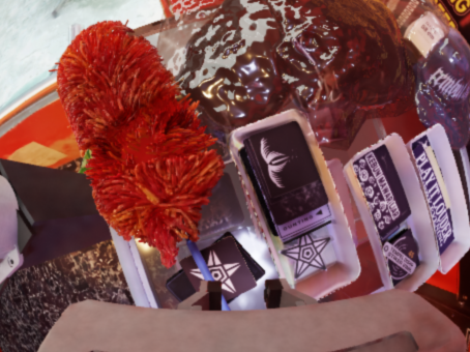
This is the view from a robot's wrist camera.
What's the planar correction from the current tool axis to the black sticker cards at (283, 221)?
4.9 centimetres right, 2.5 centimetres up.
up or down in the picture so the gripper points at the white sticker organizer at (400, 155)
Up.
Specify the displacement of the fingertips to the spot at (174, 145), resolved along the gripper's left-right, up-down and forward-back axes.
5.9 centimetres left, 10.2 centimetres up, 7.5 centimetres forward.
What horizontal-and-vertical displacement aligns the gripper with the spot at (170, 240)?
6.3 centimetres left, 1.2 centimetres up.
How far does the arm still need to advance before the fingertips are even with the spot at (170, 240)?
About 6.3 centimetres.
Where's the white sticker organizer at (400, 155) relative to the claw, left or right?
Right.
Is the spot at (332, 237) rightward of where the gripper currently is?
Yes.
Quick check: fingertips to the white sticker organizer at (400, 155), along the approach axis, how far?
About 8.7 centimetres.
